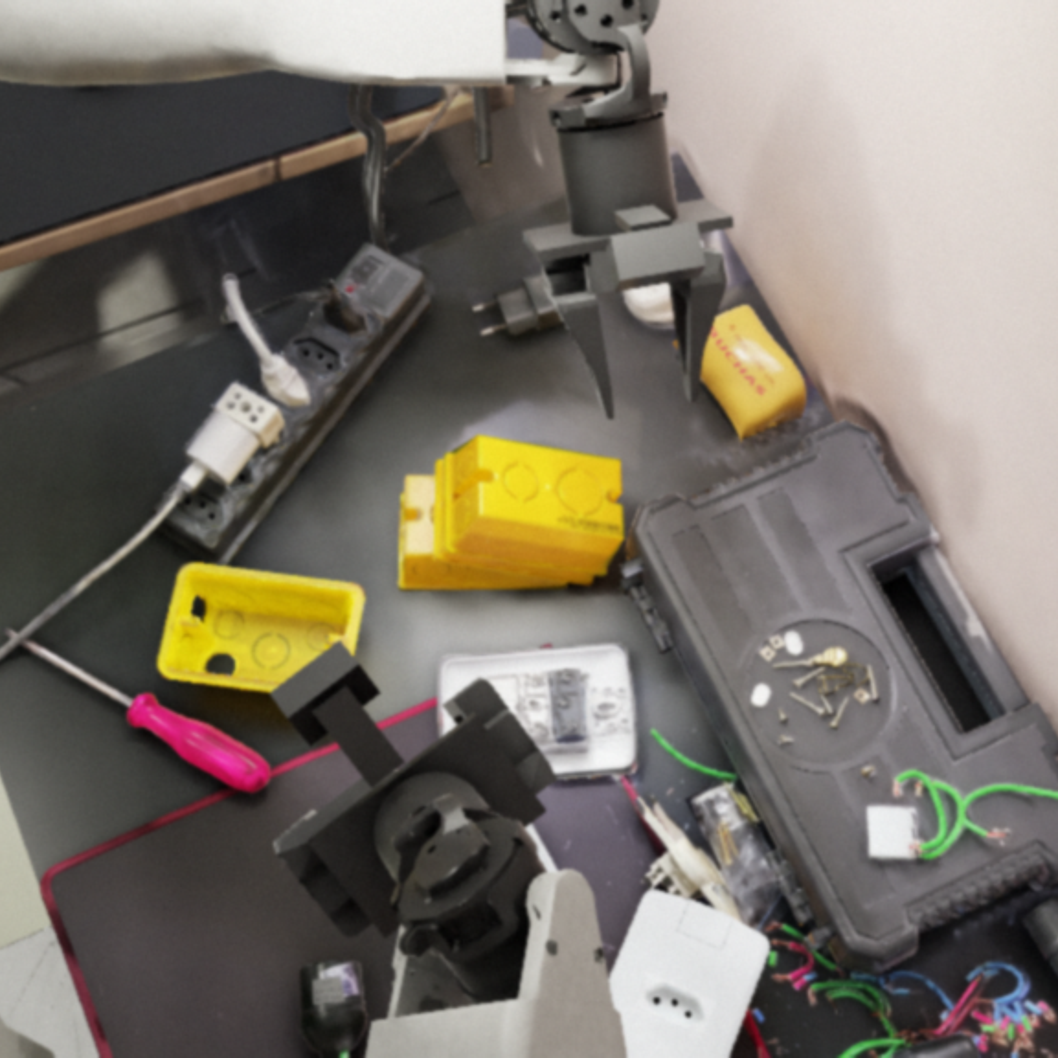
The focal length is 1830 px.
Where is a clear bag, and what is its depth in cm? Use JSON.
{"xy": [726, 832], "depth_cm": 111.2}
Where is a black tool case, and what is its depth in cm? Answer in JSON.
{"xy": [807, 518], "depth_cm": 113.9}
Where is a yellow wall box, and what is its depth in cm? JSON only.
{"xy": [572, 507], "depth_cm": 111.9}
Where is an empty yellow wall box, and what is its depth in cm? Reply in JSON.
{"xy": [283, 616], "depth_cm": 116.6}
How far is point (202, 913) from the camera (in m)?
1.090
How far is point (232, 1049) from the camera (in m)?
1.059
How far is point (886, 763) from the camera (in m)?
1.078
